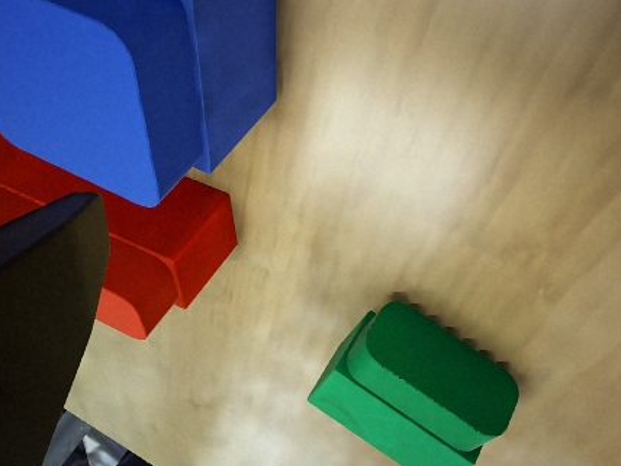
* **the green block near [430, 369] depth value:** 0.261 meters
* **the spot at pixel [161, 276] depth:** 0.265 meters
* **Distance (the spot at pixel [386, 314], the green block near [430, 369]):** 0.025 meters
